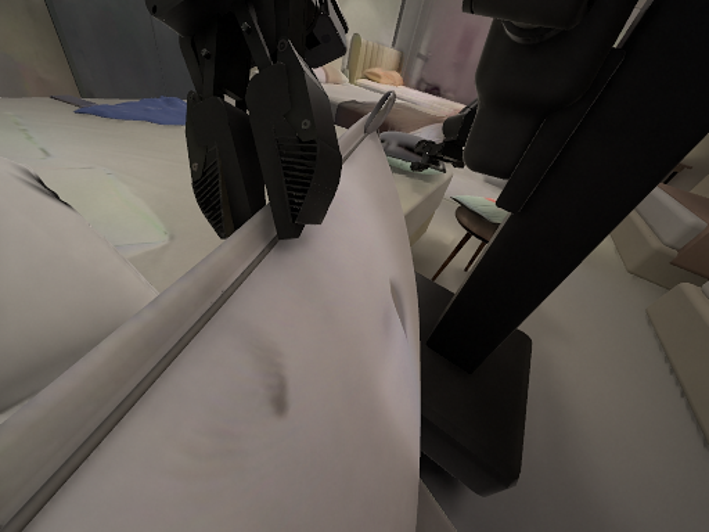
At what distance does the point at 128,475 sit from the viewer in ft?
0.23

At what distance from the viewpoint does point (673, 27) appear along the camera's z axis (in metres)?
0.35

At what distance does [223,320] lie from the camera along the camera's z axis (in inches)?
4.44

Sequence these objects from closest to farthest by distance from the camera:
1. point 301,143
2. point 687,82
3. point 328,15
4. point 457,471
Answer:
1. point 301,143
2. point 328,15
3. point 687,82
4. point 457,471

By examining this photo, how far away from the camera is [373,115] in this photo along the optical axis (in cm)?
34.2

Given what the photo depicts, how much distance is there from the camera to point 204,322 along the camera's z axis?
0.357ft

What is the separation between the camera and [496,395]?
776 millimetres

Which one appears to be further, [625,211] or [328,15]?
[625,211]

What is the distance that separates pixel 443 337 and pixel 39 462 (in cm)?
83.5

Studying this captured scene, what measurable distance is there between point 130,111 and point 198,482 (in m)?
1.58

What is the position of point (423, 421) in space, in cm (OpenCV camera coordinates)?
(18.3, 41.5, 69.8)

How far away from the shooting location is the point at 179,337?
102 millimetres

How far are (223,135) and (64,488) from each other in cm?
15.4

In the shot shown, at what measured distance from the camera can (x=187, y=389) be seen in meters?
0.09

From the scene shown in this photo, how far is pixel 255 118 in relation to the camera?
139mm

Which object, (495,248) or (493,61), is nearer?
(493,61)

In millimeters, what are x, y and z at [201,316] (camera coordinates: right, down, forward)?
(-65, 21, 111)

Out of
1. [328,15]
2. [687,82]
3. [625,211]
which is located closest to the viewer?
[328,15]

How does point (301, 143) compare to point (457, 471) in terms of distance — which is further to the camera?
point (457, 471)

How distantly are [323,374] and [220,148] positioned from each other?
138 mm

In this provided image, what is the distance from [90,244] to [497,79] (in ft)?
2.30

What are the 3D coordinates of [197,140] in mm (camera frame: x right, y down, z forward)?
(-94, -75, 156)

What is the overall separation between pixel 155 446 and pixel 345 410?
0.08 metres
